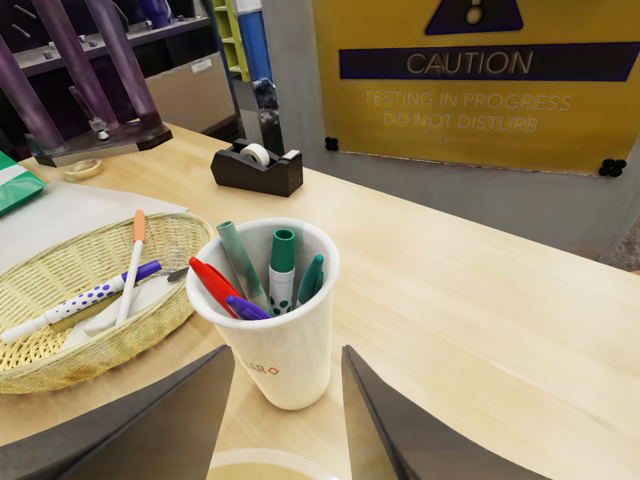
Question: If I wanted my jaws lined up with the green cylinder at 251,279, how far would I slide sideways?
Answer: 35 millimeters to the left

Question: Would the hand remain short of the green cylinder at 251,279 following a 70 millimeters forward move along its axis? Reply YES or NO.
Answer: YES

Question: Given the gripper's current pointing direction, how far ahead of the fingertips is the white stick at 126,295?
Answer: ~157 millimeters

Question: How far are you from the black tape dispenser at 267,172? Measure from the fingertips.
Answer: ~400 millimeters

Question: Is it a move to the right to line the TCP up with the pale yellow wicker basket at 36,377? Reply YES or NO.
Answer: NO

